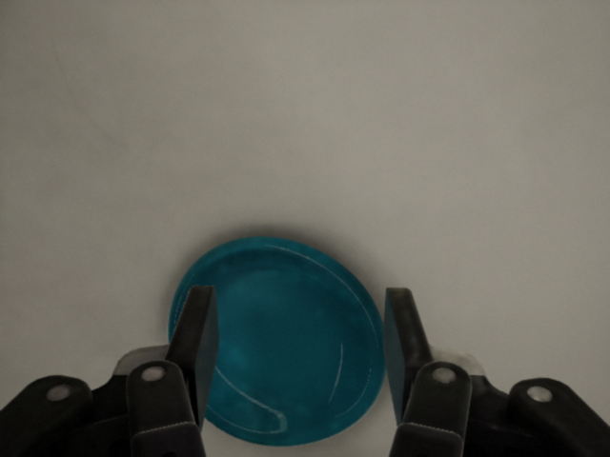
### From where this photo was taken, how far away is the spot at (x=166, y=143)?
Approx. 257 millimetres

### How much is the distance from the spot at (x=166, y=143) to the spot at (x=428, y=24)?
Approx. 113 millimetres

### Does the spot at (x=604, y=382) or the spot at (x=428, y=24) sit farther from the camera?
The spot at (x=604, y=382)

